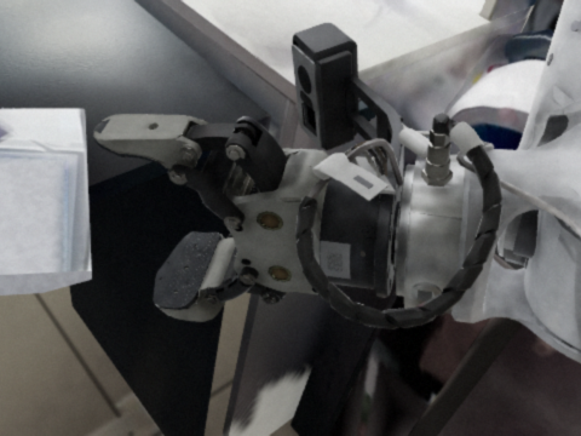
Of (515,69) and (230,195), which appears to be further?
(515,69)

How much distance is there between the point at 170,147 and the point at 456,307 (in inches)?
5.83

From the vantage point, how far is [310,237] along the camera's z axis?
236mm

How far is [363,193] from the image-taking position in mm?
224

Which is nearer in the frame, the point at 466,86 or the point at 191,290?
the point at 191,290

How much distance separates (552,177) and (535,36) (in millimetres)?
503

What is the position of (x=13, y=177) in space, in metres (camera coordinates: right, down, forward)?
(-0.185, -0.027, 0.394)

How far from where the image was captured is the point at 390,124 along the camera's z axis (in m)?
0.310

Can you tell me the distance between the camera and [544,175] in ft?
0.826

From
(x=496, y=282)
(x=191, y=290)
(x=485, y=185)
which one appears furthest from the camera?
(x=191, y=290)

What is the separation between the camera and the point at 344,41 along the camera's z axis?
0.340 meters

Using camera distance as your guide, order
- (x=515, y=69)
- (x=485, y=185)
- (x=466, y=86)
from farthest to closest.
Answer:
1. (x=466, y=86)
2. (x=515, y=69)
3. (x=485, y=185)

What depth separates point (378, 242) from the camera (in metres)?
0.270

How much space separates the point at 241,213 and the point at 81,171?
175mm

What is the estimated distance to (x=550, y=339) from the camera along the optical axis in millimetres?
294

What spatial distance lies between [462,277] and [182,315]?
180 millimetres

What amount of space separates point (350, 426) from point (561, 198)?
845 millimetres

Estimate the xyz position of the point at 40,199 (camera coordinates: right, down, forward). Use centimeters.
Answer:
(-16.3, -1.2, 38.6)

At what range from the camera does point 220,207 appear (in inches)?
11.02

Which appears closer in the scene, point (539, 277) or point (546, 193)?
point (546, 193)

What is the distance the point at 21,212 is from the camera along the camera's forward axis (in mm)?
376

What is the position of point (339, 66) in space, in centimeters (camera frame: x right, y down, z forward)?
(2.7, -8.4, 33.8)

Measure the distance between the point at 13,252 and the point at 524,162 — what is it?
285 millimetres
